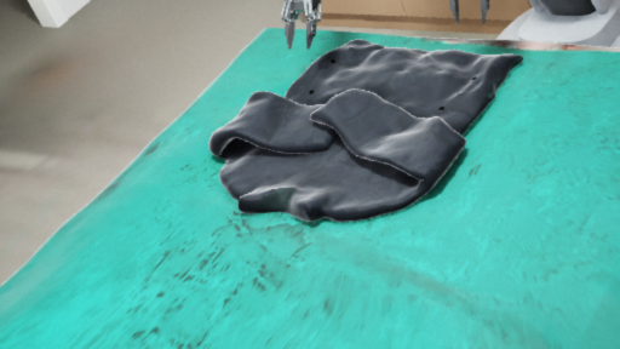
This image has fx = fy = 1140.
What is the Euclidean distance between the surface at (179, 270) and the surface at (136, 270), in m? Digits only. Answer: 0.11
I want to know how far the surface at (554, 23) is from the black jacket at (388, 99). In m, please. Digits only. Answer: 0.70
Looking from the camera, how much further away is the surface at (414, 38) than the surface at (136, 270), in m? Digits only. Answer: 0.40
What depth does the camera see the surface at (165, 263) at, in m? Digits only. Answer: 2.38
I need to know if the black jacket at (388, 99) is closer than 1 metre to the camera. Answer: No.
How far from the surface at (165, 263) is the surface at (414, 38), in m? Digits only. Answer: 0.87
